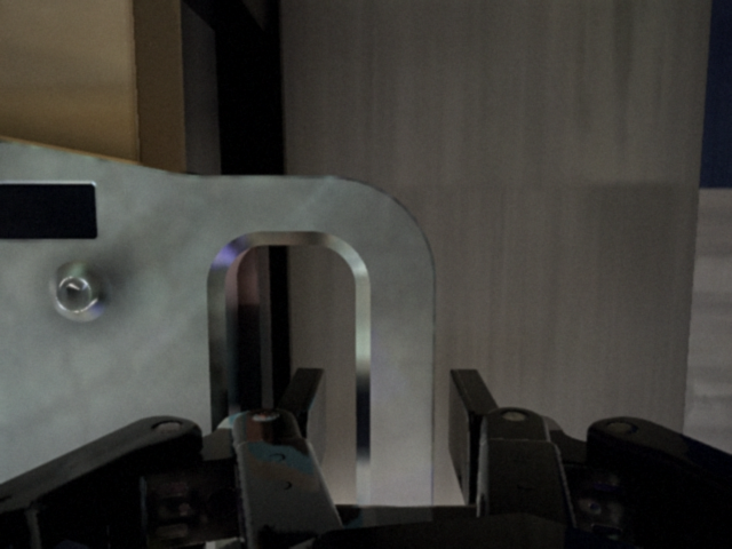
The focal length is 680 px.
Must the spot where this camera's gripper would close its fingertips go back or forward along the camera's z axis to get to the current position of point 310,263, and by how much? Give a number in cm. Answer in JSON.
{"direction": "forward", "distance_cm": 73.4}

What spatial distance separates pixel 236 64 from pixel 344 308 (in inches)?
13.43

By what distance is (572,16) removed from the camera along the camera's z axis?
2.833 feet

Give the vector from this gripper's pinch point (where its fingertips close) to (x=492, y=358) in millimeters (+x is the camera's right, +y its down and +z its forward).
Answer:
(166, 81, 750)

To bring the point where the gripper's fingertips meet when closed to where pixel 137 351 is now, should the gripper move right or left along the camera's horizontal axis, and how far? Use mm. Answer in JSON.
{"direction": "left", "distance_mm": 56}

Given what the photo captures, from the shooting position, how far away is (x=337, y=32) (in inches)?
34.19

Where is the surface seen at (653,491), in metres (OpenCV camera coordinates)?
(0.053, 0.040, 0.125)

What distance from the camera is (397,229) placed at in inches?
5.77

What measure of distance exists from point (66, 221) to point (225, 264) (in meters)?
0.035

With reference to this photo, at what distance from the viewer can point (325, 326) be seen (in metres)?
0.921

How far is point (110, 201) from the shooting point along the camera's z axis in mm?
146

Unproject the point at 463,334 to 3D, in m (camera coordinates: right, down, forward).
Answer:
(0.133, 0.081, 0.921)

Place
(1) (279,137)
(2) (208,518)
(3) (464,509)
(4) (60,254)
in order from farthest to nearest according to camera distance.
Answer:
(1) (279,137) → (4) (60,254) → (2) (208,518) → (3) (464,509)

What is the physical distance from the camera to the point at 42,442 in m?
0.154

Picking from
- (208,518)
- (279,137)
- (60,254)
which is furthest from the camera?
(279,137)

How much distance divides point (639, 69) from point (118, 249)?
86.9 centimetres

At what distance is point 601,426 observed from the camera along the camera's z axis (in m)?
0.123

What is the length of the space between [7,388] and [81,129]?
6.3 cm

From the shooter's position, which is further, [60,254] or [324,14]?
[324,14]

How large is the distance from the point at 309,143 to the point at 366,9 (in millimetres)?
183

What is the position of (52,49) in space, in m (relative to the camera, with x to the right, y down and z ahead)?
(-0.075, -0.054, 0.162)

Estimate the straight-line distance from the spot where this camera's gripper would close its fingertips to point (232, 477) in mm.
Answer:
61

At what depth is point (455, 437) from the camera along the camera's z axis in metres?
0.158

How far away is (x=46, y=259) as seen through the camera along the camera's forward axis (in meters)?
0.148

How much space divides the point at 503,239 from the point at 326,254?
23.7cm

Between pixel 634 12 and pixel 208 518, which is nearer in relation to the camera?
pixel 208 518

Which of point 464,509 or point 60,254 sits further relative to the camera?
point 60,254
